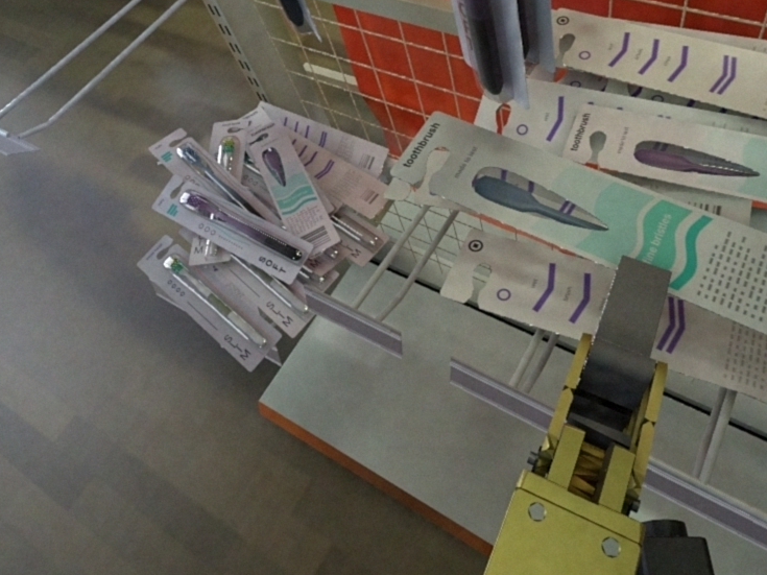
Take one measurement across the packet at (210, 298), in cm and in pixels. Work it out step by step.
Real span ≈ 5.2 cm
Opposite edges: (193, 318), (224, 284)
Span in pixels = √((224 - 193)² + (318 - 284)²) = 46 px
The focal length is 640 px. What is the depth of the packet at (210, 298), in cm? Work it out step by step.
Depth = focal length × real span / span in pixels = 640 × 5.2 / 46 = 72.3 cm
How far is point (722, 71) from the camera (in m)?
0.42
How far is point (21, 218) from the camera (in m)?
1.80
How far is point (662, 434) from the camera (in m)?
1.06
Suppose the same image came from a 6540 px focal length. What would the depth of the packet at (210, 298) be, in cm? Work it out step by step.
Depth = focal length × real span / span in pixels = 6540 × 5.2 / 46 = 739.3 cm
